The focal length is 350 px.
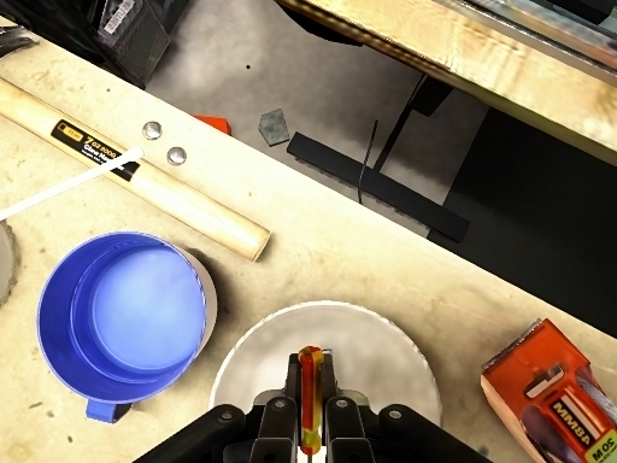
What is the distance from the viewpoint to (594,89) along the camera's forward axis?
1.367 feet

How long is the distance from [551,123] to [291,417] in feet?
1.516

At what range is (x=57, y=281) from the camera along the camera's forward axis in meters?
0.232

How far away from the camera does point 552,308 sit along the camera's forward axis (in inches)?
10.78

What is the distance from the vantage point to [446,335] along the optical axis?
0.889 ft

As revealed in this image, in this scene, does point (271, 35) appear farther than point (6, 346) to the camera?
Yes

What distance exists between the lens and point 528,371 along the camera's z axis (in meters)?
0.218

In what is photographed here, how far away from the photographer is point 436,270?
0.277 m

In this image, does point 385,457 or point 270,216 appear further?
point 270,216

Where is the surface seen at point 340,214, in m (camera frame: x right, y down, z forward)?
(0.025, -0.014, 0.281)

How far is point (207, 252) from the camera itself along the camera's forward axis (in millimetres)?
277

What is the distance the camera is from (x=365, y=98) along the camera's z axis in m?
1.258

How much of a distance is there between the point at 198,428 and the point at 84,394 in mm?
147

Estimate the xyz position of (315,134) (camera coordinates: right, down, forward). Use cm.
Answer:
(2.3, -34.2, 124.5)

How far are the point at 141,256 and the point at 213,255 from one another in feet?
0.181

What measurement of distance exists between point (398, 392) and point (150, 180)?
236 millimetres

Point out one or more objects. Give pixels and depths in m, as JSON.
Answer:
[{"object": "blue round container", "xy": [130, 296], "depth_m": 0.270}, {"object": "white zip tie", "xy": [112, 164], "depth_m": 0.223}, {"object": "orange red tape dispenser", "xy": [564, 402], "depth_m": 0.209}]

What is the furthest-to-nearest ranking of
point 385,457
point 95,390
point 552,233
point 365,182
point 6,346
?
point 552,233, point 365,182, point 6,346, point 95,390, point 385,457
